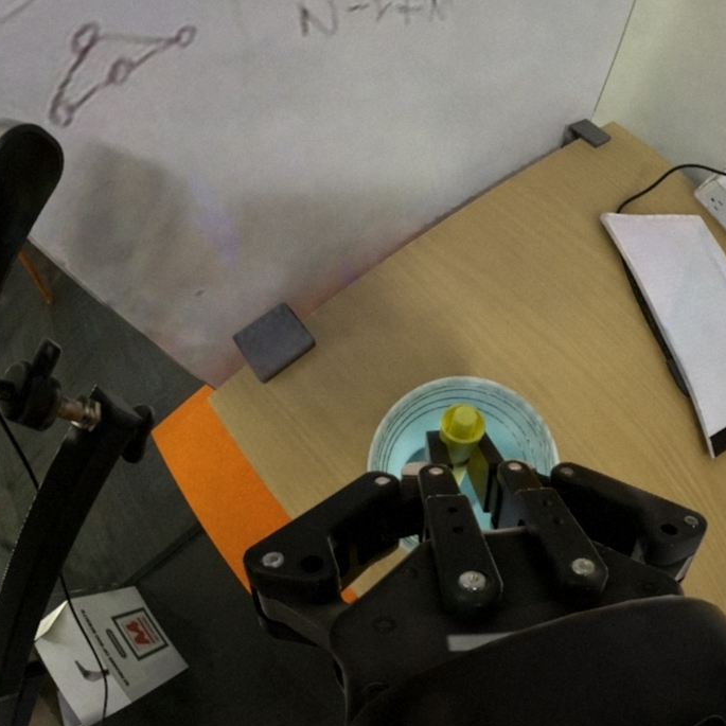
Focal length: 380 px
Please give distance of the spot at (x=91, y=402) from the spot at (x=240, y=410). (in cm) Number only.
16.8
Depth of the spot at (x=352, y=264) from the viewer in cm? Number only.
38.4
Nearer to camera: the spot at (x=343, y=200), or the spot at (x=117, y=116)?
spot at (x=117, y=116)
